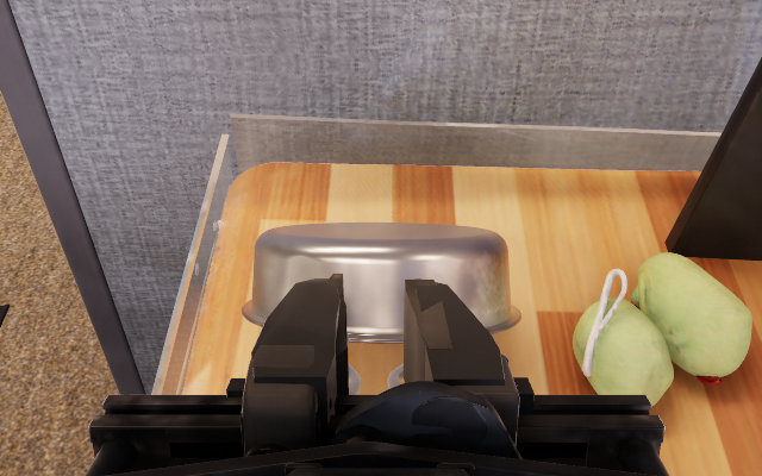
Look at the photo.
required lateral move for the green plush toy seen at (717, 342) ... Right
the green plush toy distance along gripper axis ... 0.079 m
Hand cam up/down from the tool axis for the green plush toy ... Down
